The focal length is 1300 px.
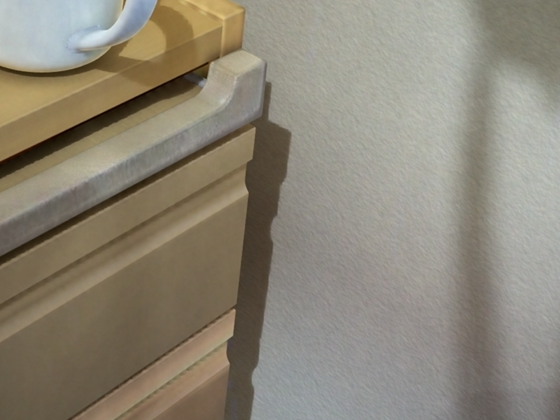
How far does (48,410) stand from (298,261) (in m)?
0.268

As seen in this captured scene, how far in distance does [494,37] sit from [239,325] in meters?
0.353

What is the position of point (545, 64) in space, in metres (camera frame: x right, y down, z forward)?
(0.148, -0.081, 0.722)

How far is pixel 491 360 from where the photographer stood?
839 mm

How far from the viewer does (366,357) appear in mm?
916

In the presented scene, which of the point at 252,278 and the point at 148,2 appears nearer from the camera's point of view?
the point at 148,2

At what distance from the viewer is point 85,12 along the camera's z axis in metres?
0.614

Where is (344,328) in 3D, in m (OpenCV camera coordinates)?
(0.046, 0.084, 0.919)

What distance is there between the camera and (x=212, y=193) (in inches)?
29.16

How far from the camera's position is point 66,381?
70.4cm

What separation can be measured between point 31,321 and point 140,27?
163 millimetres

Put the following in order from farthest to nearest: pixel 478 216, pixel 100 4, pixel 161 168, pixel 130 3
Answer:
pixel 478 216, pixel 161 168, pixel 100 4, pixel 130 3

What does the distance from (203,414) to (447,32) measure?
0.294m

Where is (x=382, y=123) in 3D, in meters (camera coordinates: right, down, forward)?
(0.065, -0.054, 0.818)

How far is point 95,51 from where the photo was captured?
2.080ft

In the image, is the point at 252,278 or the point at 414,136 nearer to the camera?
the point at 414,136

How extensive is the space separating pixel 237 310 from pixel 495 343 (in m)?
0.232

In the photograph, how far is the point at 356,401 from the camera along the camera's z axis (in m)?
0.942

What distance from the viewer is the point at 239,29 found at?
714mm

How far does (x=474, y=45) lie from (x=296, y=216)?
211 mm

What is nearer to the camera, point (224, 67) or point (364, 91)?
point (224, 67)

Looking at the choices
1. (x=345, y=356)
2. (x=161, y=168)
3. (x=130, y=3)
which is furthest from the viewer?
(x=345, y=356)

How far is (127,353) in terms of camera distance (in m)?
0.740
